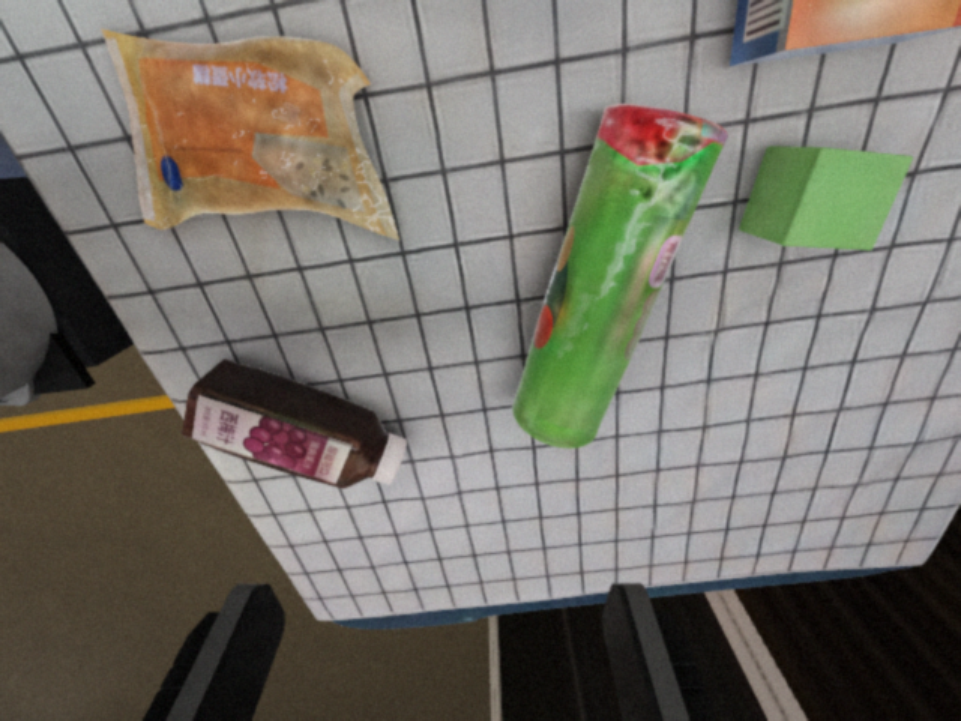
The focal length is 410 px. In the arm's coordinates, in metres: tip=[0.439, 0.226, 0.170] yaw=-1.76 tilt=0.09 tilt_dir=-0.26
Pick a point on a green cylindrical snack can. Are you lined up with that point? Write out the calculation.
Green cylindrical snack can: pixel (608, 241)
Spot straight below the gripper: (465, 297)
Offset right in the picture ≈ 0.082 m
Offset up in the picture ≈ 0.054 m
Picture right, in the arm's axes = (cos(yaw), sin(yaw)) = (cos(-1.76), sin(-1.76)) = (-0.188, -0.982)
Picture up, in the arm's axes = (-sin(yaw), cos(yaw)) = (0.982, -0.188)
Move = offset right · picture right + offset up · picture up = 0.082 · (-0.188, -0.982) + 0.054 · (0.982, -0.188) = (0.038, -0.091) m
New position = tip + move = (0.439, 0.226) + (0.038, -0.091) = (0.477, 0.135) m
Length of the move = √(0.038² + (-0.091)²) = 0.099 m
Lined up (within 0.02 m)? 0.099 ≥ 0.02, so no
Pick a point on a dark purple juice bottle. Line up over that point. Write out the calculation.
Dark purple juice bottle: pixel (335, 430)
Spot straight below the gripper: (465, 297)
Offset right in the picture ≈ -0.097 m
Offset up in the picture ≈ -0.088 m
Picture right, in the arm's axes = (cos(yaw), sin(yaw)) = (cos(-1.76), sin(-1.76)) = (-0.188, -0.982)
Picture up, in the arm's axes = (-sin(yaw), cos(yaw)) = (0.982, -0.188)
Move = offset right · picture right + offset up · picture up = -0.097 · (-0.188, -0.982) + (-0.088) · (0.982, -0.188) = (-0.068, 0.112) m
New position = tip + move = (0.439, 0.226) + (-0.068, 0.112) = (0.371, 0.338) m
Length of the move = √((-0.068)² + 0.112²) = 0.131 m
Lined up before the move (within 0.02 m)? 0.131 ≥ 0.02, so no
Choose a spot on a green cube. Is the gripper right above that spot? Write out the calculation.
Green cube: pixel (807, 212)
Spot straight below the gripper: (465, 297)
Offset right in the picture ≈ 0.196 m
Offset up in the picture ≈ 0.067 m
Picture right, in the arm's axes = (cos(yaw), sin(yaw)) = (cos(-1.76), sin(-1.76)) = (-0.188, -0.982)
Picture up, in the arm's axes = (-sin(yaw), cos(yaw)) = (0.982, -0.188)
Move = offset right · picture right + offset up · picture up = 0.196 · (-0.188, -0.982) + 0.067 · (0.982, -0.188) = (0.029, -0.205) m
New position = tip + move = (0.439, 0.226) + (0.029, -0.205) = (0.468, 0.021) m
Length of the move = √(0.029² + (-0.205)²) = 0.207 m
Lined up (within 0.02 m)? 0.207 ≥ 0.02, so no
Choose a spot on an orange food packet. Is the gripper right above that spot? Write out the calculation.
Orange food packet: pixel (200, 137)
Spot straight below the gripper: (465, 297)
Offset right in the picture ≈ -0.144 m
Offset up in the picture ≈ 0.105 m
Picture right, in the arm's axes = (cos(yaw), sin(yaw)) = (cos(-1.76), sin(-1.76)) = (-0.188, -0.982)
Picture up, in the arm's axes = (-sin(yaw), cos(yaw)) = (0.982, -0.188)
Move = offset right · picture right + offset up · picture up = -0.144 · (-0.188, -0.982) + 0.105 · (0.982, -0.188) = (0.130, 0.122) m
New position = tip + move = (0.439, 0.226) + (0.130, 0.122) = (0.569, 0.348) m
Length of the move = √(0.130² + 0.122²) = 0.178 m
Lined up (within 0.02 m)? 0.178 ≥ 0.02, so no
